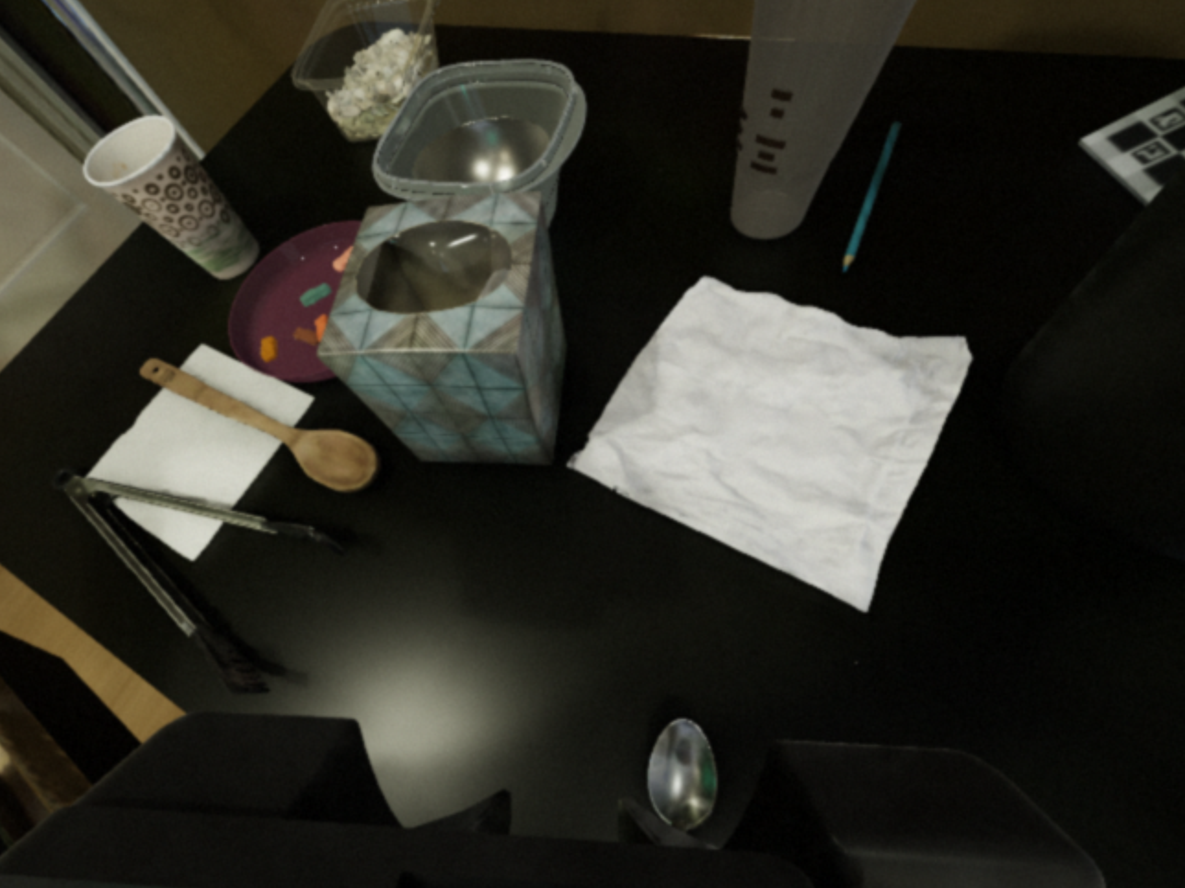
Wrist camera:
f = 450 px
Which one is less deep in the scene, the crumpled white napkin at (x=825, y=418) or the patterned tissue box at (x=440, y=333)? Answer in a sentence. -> Looking at the crumpled white napkin at (x=825, y=418) and the patterned tissue box at (x=440, y=333), the camera sits closer to the patterned tissue box.
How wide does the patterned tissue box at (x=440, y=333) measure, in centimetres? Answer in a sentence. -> Side to side, the width of the patterned tissue box at (x=440, y=333) is about 15.8 cm.
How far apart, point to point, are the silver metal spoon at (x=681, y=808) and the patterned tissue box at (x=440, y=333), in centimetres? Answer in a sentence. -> The distance from the silver metal spoon at (x=681, y=808) to the patterned tissue box at (x=440, y=333) is 28.3 cm.
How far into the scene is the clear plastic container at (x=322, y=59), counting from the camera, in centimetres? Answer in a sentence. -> Along the camera's viewing axis, the clear plastic container at (x=322, y=59) is 51.2 cm out.
